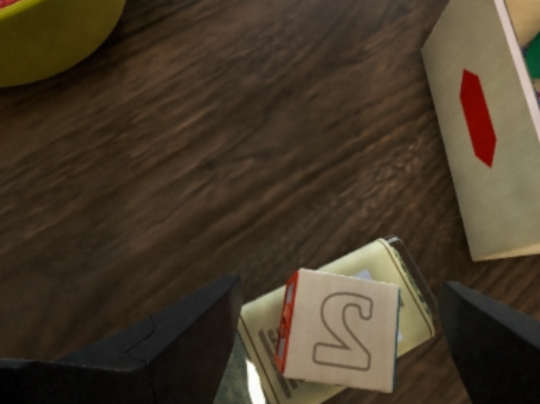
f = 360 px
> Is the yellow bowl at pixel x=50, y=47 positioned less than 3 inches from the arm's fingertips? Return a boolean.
False
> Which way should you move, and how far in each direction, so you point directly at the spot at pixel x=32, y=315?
You'd go 5.1 inches to the left and 1.3 inches down.
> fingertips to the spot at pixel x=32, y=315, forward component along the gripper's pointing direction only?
Looks like 1.3 inches.
